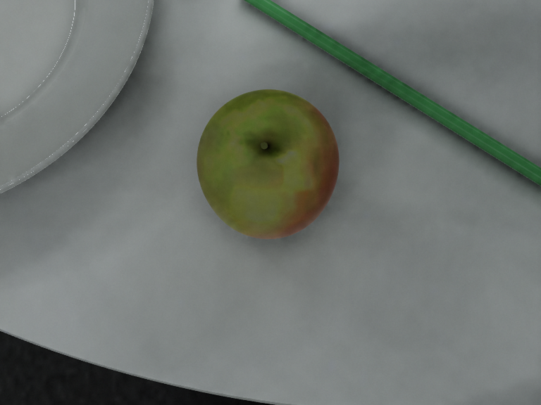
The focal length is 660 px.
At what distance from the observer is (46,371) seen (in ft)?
3.389

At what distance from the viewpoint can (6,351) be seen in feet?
3.423

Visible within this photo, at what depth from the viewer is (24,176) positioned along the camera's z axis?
0.319 m

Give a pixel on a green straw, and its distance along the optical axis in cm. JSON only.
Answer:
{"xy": [370, 69], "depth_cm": 36.0}

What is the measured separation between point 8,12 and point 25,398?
805mm

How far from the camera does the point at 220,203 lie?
293 millimetres

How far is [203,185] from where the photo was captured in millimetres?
299

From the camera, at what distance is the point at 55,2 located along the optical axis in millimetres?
373

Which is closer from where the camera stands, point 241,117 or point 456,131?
point 241,117

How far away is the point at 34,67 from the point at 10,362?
803 mm

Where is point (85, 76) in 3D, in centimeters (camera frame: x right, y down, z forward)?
(-9.6, -6.5, 34.3)

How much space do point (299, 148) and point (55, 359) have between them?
87.3 centimetres

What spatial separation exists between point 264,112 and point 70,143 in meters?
0.102

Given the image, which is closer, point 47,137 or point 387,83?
point 47,137

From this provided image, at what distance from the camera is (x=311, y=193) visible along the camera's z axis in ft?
0.944

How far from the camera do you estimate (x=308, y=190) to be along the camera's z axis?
28.6 centimetres

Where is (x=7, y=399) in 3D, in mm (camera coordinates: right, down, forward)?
(-407, 304, 1022)

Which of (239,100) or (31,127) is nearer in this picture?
(239,100)
